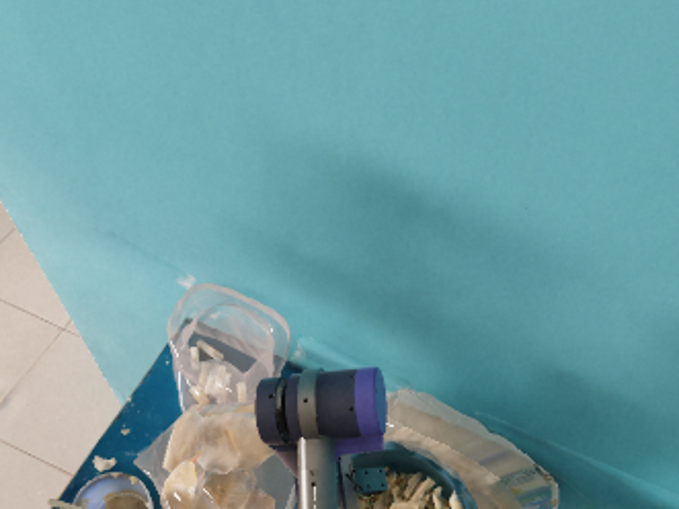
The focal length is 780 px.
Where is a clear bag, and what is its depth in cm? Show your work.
Position in the image: (216, 317)
Edge pixels: (170, 351), (291, 336)
Size in the image = sqrt((291 - 170)^2 + (351 - 336)^2) = 122 px
Actual size ≈ 15.7 cm
Distance = focal length * actual size / size in the image = 780 * 15.7 / 122 = 100.4 cm
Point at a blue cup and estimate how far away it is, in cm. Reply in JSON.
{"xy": [120, 485], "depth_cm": 102.1}
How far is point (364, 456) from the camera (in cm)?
102.2
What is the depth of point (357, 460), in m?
1.027
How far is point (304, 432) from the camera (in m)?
0.641
